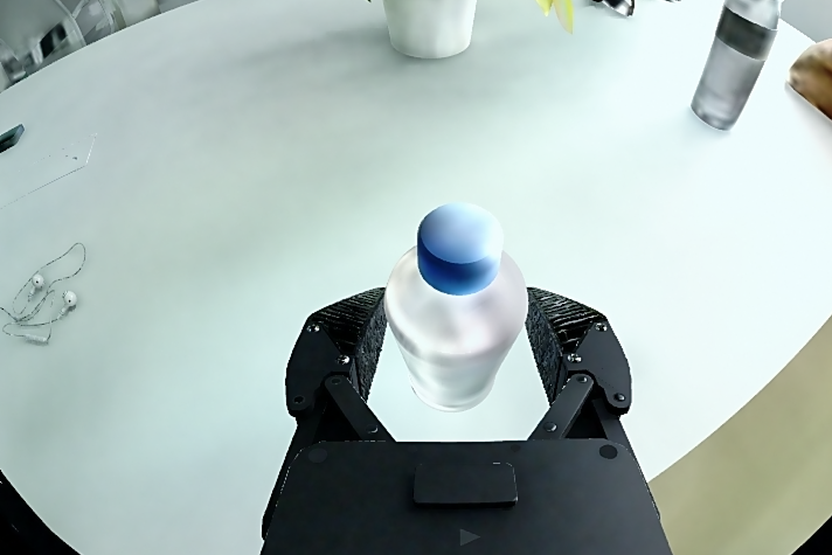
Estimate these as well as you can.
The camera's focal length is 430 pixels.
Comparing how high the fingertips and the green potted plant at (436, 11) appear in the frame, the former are lower.
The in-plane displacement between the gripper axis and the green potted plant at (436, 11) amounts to 1 inch left and 8 inches up.
